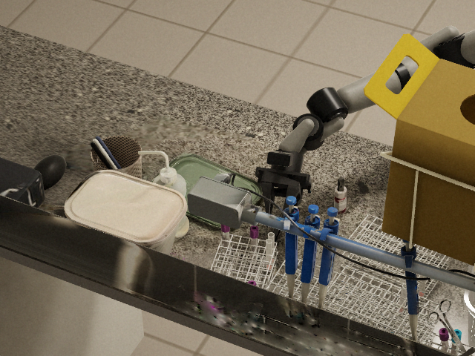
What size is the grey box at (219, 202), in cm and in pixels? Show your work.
Real size ≈ 12.0 cm
Opposite edges: (189, 192), (256, 214)
Size in the image = sqrt((256 - 189)^2 + (214 - 192)^2) = 71 px
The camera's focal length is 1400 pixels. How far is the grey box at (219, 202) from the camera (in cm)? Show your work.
Distance = focal length * real size / size in the image = 1400 * 12.0 / 71 = 236.6 cm
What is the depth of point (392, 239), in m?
2.593
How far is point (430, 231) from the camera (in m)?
2.128
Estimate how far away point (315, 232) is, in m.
2.259
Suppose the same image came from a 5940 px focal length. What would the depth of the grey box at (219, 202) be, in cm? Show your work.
Distance = focal length * real size / size in the image = 5940 * 12.0 / 71 = 1003.9 cm
